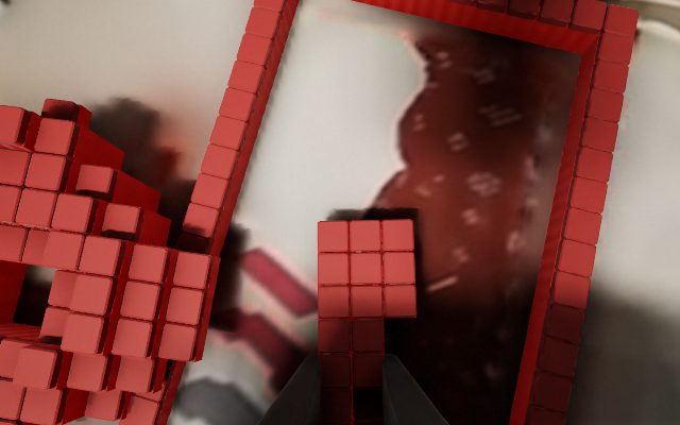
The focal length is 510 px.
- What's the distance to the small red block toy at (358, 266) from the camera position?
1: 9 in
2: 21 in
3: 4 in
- 3: 4 in
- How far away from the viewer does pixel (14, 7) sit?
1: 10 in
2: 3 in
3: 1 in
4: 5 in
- 4: 5 in
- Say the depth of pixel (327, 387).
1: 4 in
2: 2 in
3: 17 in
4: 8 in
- 1: 4 in
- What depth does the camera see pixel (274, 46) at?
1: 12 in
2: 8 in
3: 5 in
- 3: 5 in
